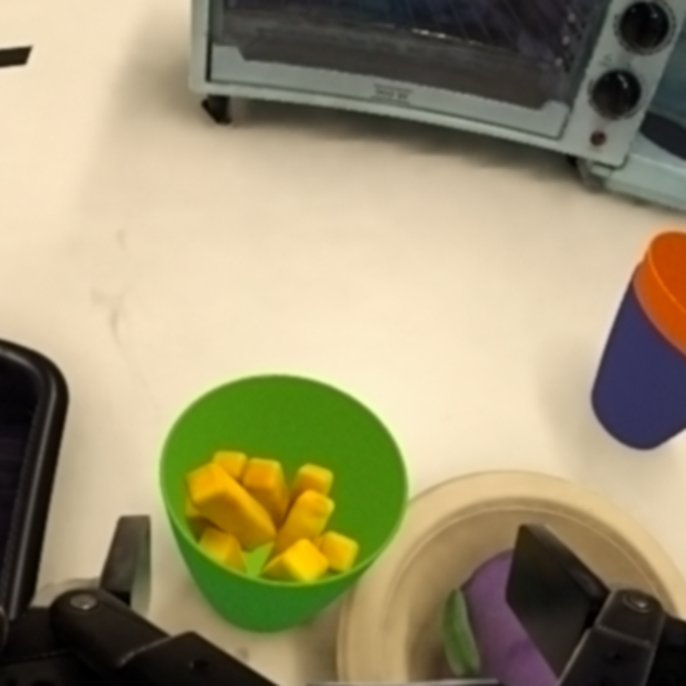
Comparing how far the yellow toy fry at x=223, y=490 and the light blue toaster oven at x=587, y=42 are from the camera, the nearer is the yellow toy fry.
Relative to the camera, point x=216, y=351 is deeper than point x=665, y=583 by 3 in.
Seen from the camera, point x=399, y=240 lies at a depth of 17 in.
